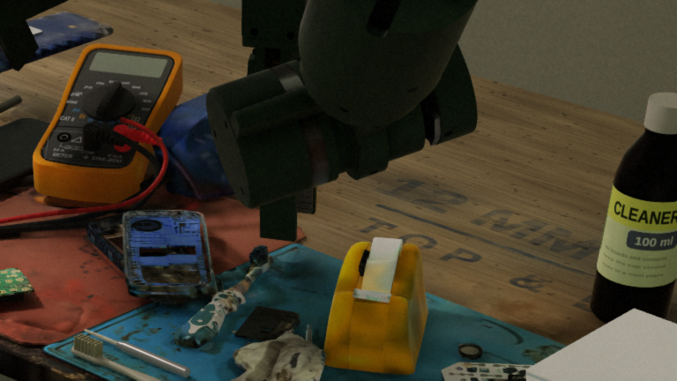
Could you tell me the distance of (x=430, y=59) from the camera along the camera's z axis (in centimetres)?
130.5

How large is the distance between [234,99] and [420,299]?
368 millimetres

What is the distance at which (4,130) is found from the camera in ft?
6.699

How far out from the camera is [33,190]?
6.436 feet

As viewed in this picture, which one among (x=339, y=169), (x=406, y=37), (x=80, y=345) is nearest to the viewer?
(x=406, y=37)

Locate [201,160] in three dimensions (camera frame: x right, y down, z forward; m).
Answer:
(-0.098, -0.022, 1.952)

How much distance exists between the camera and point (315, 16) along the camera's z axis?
4.319 feet

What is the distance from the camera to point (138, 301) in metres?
1.798

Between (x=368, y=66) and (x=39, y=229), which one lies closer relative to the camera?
(x=368, y=66)

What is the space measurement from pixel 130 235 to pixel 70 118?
0.139 metres

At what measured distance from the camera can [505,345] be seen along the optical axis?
1.768m

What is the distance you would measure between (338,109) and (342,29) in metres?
0.109

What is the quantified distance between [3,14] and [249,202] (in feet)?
0.584

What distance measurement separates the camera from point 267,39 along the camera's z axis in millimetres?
1681

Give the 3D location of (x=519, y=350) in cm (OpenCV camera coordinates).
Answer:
(11.7, 10.3, 176.2)

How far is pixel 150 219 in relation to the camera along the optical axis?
1.888m

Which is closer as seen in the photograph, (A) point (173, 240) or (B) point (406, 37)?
(B) point (406, 37)
